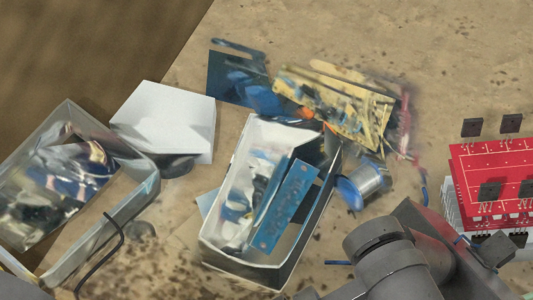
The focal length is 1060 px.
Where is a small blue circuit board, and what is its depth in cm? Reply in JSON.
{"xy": [270, 231], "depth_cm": 118.4}
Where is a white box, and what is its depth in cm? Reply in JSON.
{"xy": [157, 114], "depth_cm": 130.5}
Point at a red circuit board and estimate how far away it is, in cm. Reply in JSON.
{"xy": [509, 177], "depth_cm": 114.6}
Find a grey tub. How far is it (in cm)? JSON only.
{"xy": [56, 123], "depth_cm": 129.5}
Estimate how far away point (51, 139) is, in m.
1.30
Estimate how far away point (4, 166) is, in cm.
123.6
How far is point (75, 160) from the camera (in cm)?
126.1
